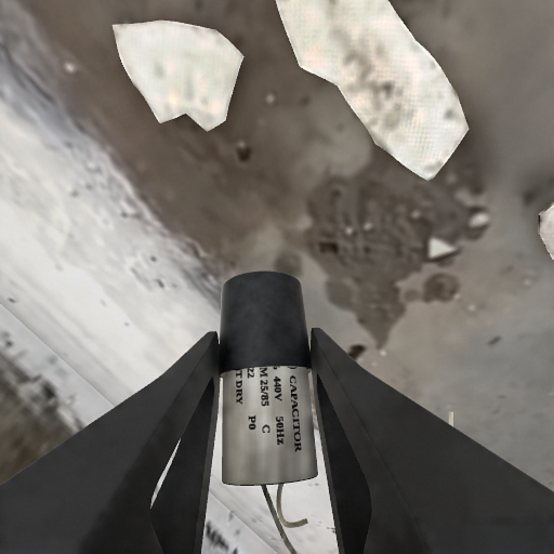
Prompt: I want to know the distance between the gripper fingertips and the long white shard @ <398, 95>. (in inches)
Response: 4

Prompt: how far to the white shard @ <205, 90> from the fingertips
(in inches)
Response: 3

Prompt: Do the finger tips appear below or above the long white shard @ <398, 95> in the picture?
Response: below

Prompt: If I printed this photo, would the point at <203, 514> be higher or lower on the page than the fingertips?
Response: lower

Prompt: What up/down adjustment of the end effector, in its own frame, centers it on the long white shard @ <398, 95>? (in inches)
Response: up: 3

